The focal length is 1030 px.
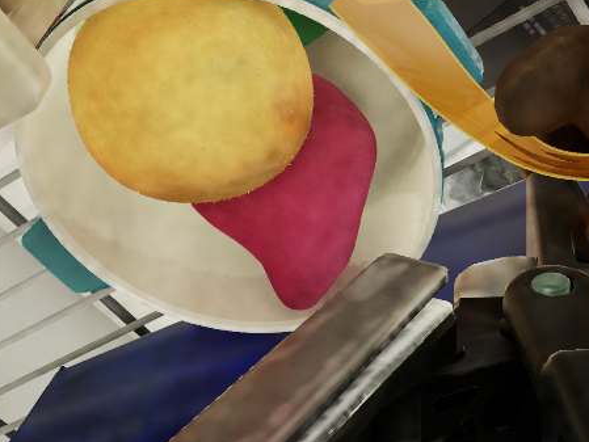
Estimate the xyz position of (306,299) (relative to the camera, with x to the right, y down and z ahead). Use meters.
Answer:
(0.005, 0.026, 0.340)

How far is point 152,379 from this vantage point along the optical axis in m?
0.403

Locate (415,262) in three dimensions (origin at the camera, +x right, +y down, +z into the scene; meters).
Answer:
(0.015, 0.005, 0.124)

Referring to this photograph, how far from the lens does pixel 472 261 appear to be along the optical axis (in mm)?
334

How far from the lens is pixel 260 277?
1.195ft

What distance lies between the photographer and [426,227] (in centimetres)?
30.9

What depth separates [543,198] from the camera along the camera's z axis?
154mm

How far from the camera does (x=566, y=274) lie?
0.127m

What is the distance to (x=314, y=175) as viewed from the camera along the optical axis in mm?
317

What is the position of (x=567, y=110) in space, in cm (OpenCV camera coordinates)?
(4.2, -1.7, 15.5)

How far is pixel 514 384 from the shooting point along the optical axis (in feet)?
0.406

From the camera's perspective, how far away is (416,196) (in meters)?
0.337
